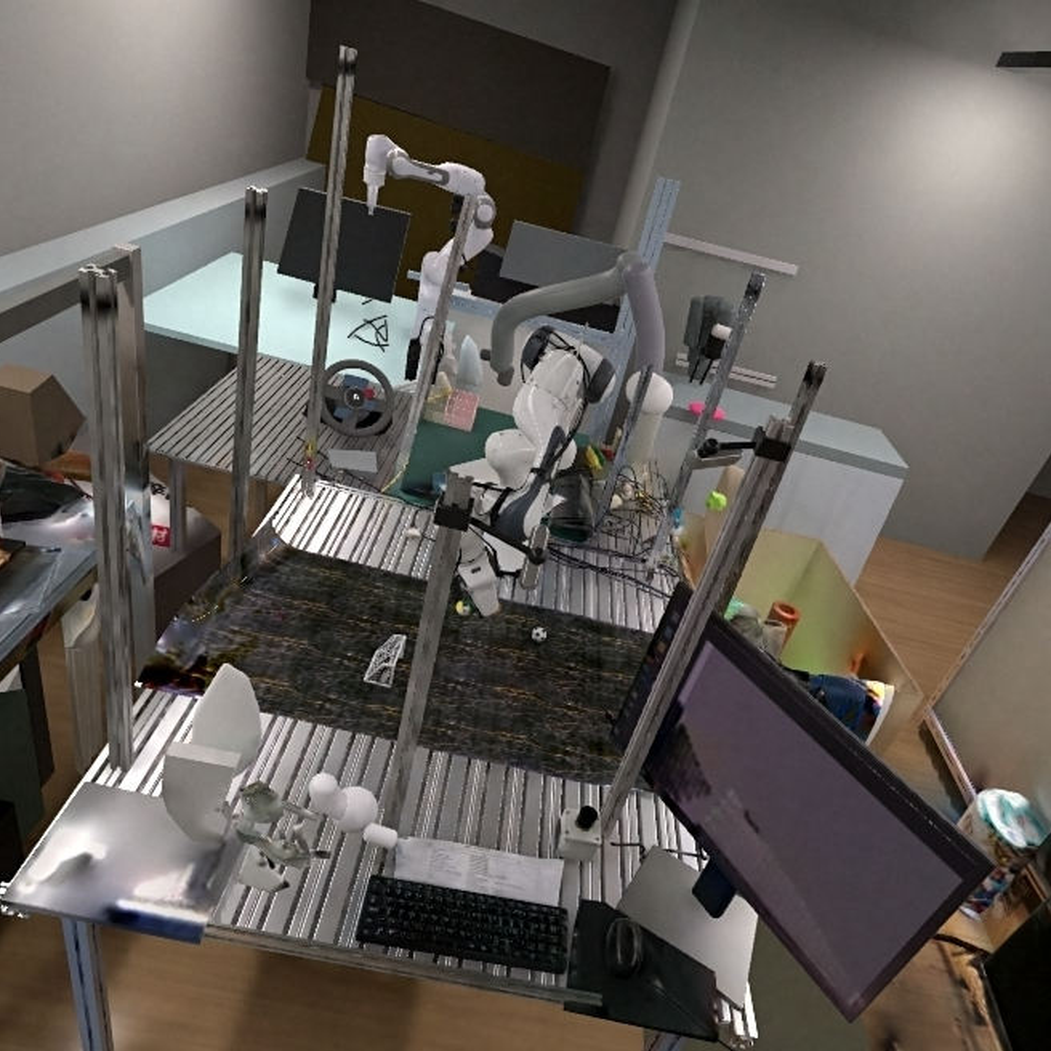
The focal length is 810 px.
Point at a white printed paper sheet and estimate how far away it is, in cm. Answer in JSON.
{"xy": [425, 853], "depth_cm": 143.7}
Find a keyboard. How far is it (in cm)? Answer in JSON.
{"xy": [428, 923], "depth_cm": 131.5}
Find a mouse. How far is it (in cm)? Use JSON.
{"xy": [625, 957], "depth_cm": 132.5}
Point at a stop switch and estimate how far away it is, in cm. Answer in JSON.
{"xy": [585, 838], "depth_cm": 148.8}
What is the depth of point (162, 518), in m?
2.832
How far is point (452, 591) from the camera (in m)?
1.680
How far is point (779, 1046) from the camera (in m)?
2.117
